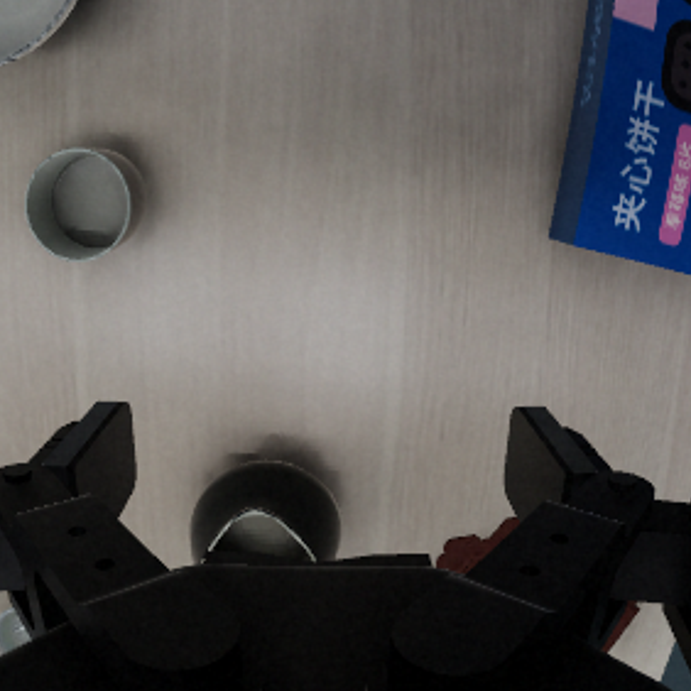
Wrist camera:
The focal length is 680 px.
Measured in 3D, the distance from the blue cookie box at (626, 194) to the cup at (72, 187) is 298 millimeters.
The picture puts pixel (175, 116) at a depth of 346 millimeters.
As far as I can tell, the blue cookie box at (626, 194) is 325 millimeters from the camera.
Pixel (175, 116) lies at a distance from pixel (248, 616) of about 322 millimeters.
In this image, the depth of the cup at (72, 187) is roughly 348 millimeters.
